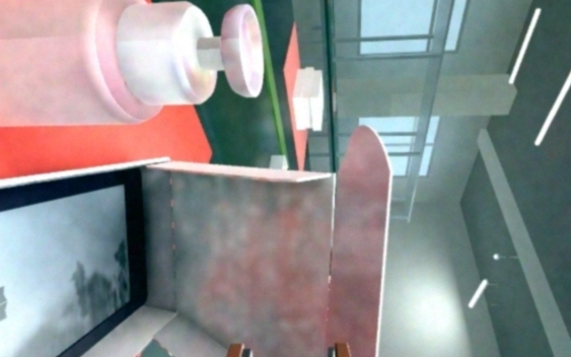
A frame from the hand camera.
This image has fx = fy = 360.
depth to the pinkish bottle at (42, 72): 14 cm
Euclidean the pinkish bottle at (42, 72)–the spot at pixel (118, 86): 3 cm
farther from camera (the spot at pixel (7, 273) vs the spot at pixel (55, 41)): The spot at pixel (7, 273)
distance between the spot at pixel (7, 273) and the spot at pixel (55, 41): 12 cm
measured depth of the spot at pixel (103, 209): 26 cm
farther object (the spot at pixel (82, 134) | the spot at pixel (367, 275)): The spot at pixel (82, 134)
